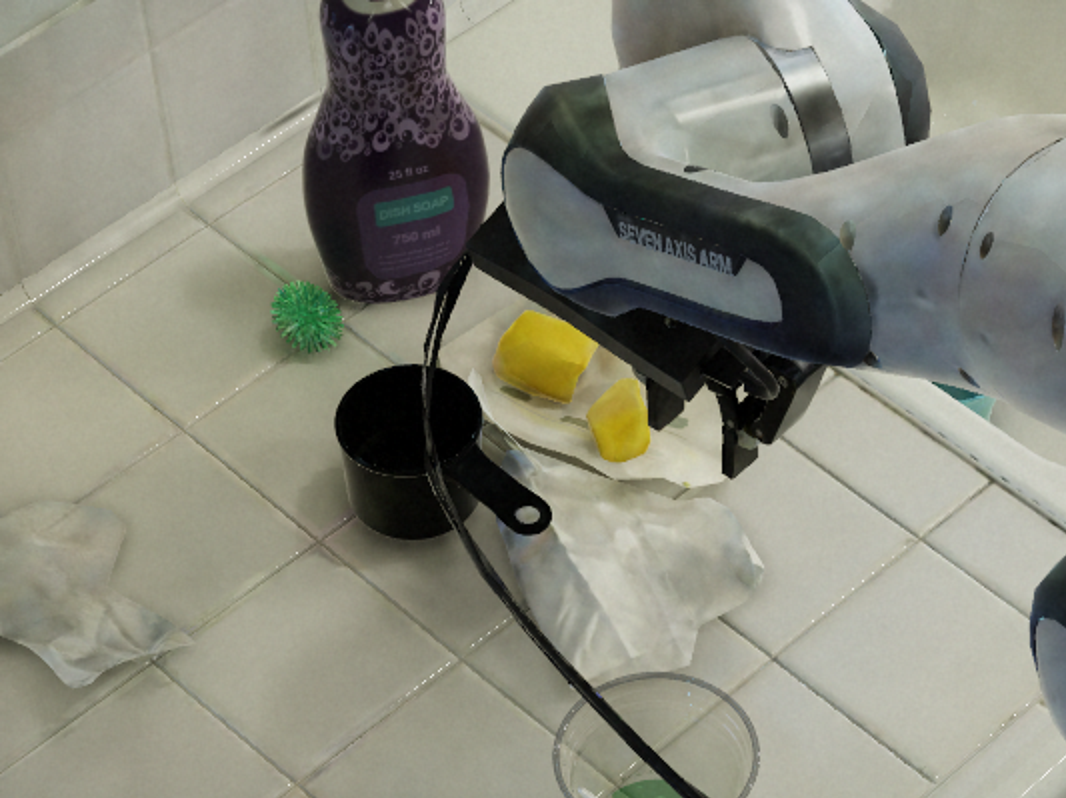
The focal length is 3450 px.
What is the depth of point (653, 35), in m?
1.500
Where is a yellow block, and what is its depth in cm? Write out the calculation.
Position in the image: (623, 431)
Opposite edges: (609, 388), (629, 459)
Span in pixels = sqrt((629 - 609)^2 + (459 - 388)^2) = 74 px
True span ≈ 4.0 cm
Distance from the camera = focal length * true span / span in pixels = 3450 * 4.0 / 74 = 186.5 cm
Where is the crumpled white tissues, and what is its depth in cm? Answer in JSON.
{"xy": [73, 579], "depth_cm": 178.8}
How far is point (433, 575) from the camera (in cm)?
179.2
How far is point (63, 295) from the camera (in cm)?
193.3
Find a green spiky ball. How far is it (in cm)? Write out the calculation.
Position in the image: (299, 307)
Opposite edges: (278, 296), (331, 335)
Span in pixels = sqrt((331 - 278)^2 + (335 - 296)^2) = 66 px
True span ≈ 3.6 cm
Distance from the camera = focal length * true span / span in pixels = 3450 * 3.6 / 66 = 188.2 cm
